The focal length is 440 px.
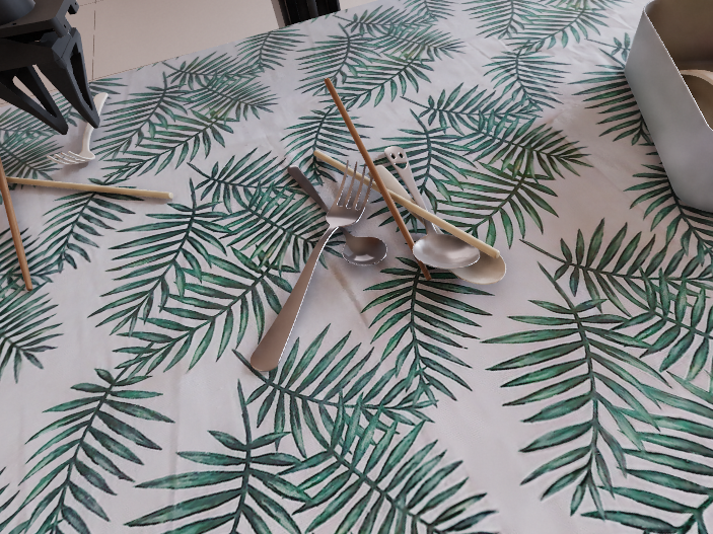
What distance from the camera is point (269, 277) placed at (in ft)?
1.087

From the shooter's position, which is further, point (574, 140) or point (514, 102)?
point (514, 102)

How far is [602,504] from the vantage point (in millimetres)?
197

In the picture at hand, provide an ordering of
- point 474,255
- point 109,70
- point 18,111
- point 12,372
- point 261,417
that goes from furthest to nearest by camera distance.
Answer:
point 109,70 > point 18,111 > point 12,372 > point 474,255 > point 261,417

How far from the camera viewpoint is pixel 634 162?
34.7 cm

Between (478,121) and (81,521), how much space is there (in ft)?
1.357

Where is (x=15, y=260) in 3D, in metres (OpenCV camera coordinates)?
(-0.270, -0.001, 0.387)

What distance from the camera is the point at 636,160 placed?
348mm

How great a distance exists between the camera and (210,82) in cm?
53.2

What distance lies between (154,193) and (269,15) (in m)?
1.872

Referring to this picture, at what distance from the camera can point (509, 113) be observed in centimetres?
41.4

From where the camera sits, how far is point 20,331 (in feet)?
1.102

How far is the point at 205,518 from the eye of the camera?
229 mm

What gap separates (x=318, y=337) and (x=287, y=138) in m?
0.228

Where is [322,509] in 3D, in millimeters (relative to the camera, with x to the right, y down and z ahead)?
(-17, 126, 220)

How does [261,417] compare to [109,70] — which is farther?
[109,70]

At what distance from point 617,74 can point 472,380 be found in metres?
0.361
